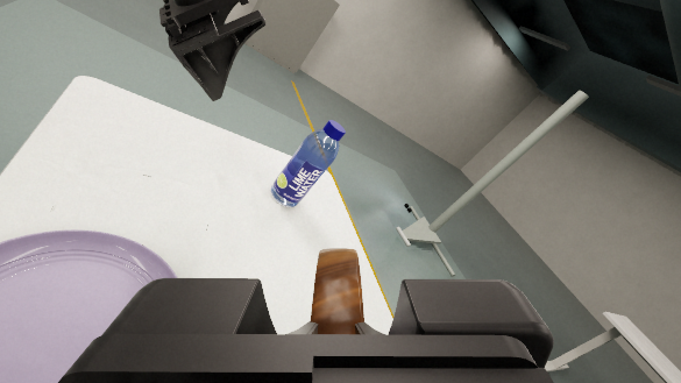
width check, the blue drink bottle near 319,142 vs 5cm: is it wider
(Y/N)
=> Y.
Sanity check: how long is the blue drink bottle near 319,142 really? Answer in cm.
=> 20.7cm.
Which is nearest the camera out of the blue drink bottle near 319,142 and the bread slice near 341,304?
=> The bread slice.
